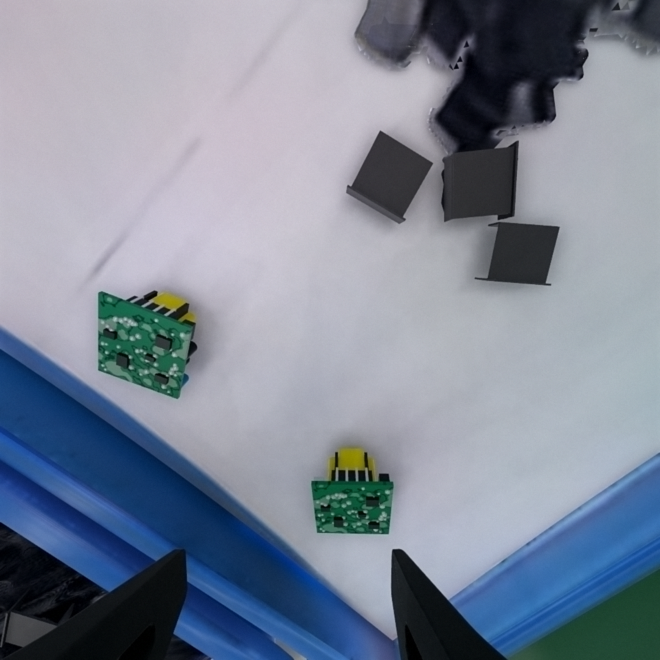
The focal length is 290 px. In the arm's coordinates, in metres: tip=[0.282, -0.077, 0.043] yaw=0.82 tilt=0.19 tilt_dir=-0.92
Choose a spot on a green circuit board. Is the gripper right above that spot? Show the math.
Green circuit board: pixel (147, 350)
Spot straight below the gripper: (309, 441)
Gap right in the image ≈ -0.057 m
Gap up in the image ≈ 0.051 m
Image right, in the arm's axes = (cos(yaw), sin(yaw)) = (cos(0.82), sin(0.82)) = (0.682, 0.731)
Image up, in the arm's axes = (-sin(yaw), cos(yaw)) = (-0.731, 0.682)
Move = gap right × image right + gap up × image up = -0.057 × (0.682, 0.731) + 0.051 × (-0.731, 0.682) = (-0.076, -0.007) m
Goal = tip + move = (0.282, -0.077) + (-0.076, -0.007) = (0.206, -0.084) m
Length of the move = √((-0.076)² + (-0.007)²) = 0.076 m
Lined up (within 0.02 m)? 0.076 ≥ 0.02, so no
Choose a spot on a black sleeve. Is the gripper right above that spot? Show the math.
Black sleeve: pixel (521, 245)
Spot straight below the gripper: (309, 441)
Gap right in the image ≈ 0.078 m
Gap up in the image ≈ 0.088 m
Image right, in the arm's axes = (cos(yaw), sin(yaw)) = (cos(0.82), sin(0.82)) = (0.682, 0.731)
Image up, in the arm's axes = (-sin(yaw), cos(yaw)) = (-0.731, 0.682)
Move = gap right × image right + gap up × image up = 0.078 × (0.682, 0.731) + 0.088 × (-0.731, 0.682) = (-0.011, 0.117) m
Goal = tip + move = (0.282, -0.077) + (-0.011, 0.117) = (0.271, 0.040) m
Length of the move = √((-0.011)² + 0.117²) = 0.118 m
Lined up (within 0.02 m)? 0.118 ≥ 0.02, so no
